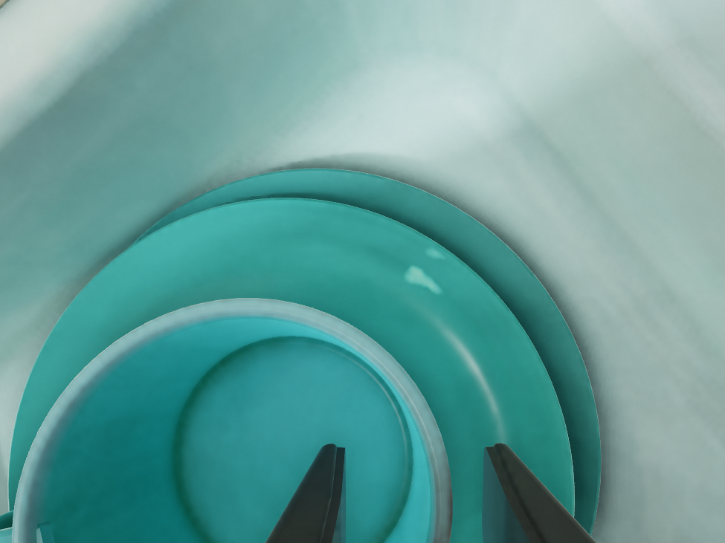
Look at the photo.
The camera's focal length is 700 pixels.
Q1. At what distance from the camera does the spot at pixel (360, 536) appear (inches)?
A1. 4.9

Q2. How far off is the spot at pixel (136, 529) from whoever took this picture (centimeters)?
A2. 11.3

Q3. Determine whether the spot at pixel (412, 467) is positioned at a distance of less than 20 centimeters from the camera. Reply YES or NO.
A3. YES

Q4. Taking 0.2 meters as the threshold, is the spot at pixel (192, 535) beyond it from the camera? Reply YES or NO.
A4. NO

